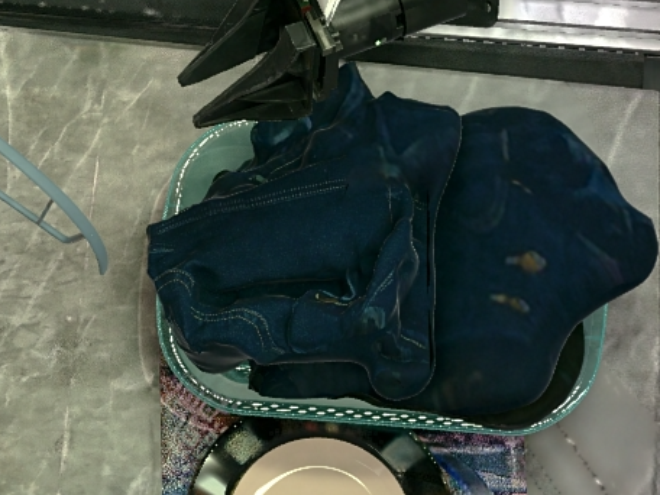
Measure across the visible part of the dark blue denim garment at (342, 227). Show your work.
Real span ≈ 20.7 cm
Edges: (183, 209), (434, 238)
Apparent span = √((434 − 183)² + (238 − 209)²) = 253 px
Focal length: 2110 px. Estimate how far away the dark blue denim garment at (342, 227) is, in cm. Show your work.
Distance = focal length × real span ÷ apparent span = 2110 × 20.7 ÷ 253 = 172.6 cm
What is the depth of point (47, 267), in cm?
186.4
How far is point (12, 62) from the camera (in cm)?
190.8
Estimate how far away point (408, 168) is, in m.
1.74
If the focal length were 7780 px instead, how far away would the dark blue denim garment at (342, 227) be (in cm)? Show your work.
Distance = focal length × real span ÷ apparent span = 7780 × 20.7 ÷ 253 = 636.5 cm
